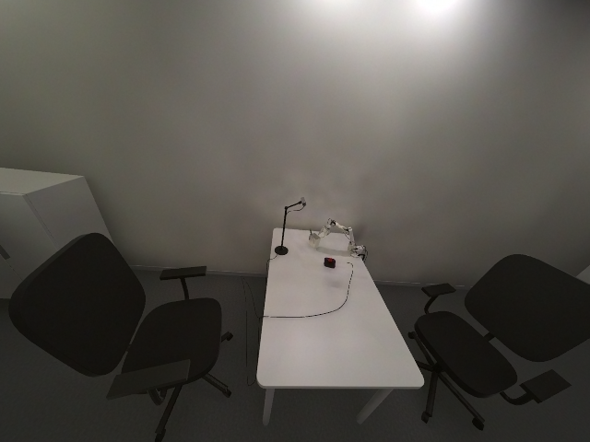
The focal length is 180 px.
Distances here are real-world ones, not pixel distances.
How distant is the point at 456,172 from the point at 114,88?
106.14 inches

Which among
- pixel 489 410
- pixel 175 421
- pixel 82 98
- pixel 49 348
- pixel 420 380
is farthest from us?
pixel 489 410

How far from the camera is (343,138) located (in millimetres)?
1449

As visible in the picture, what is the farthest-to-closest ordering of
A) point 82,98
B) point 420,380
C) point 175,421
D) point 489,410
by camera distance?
point 489,410 > point 82,98 > point 175,421 > point 420,380

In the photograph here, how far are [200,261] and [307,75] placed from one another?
1.96 meters

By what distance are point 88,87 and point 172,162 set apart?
24.64 inches

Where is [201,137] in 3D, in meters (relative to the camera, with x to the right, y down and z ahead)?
(-0.712, -0.635, 1.408)

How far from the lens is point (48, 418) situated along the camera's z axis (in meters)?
1.06

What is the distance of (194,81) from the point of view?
1.24 metres

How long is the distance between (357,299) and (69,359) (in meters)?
1.30

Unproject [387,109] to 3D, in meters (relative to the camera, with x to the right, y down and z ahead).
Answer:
(0.682, -0.824, 1.360)

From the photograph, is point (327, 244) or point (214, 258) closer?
point (327, 244)

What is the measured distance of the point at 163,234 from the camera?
1821 mm

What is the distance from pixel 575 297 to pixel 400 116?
56.57 inches

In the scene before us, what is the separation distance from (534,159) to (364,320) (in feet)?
6.77

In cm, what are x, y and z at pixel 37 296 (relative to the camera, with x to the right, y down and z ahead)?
(-83.0, 24.5, 59.5)

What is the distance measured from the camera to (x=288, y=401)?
4.090ft

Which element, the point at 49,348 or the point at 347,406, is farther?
the point at 347,406

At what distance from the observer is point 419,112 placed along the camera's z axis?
1.38 m

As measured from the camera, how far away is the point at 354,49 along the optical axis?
118.7cm

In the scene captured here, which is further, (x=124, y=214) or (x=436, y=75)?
(x=124, y=214)

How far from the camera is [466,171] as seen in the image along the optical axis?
5.318ft

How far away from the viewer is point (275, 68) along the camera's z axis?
122.0 cm
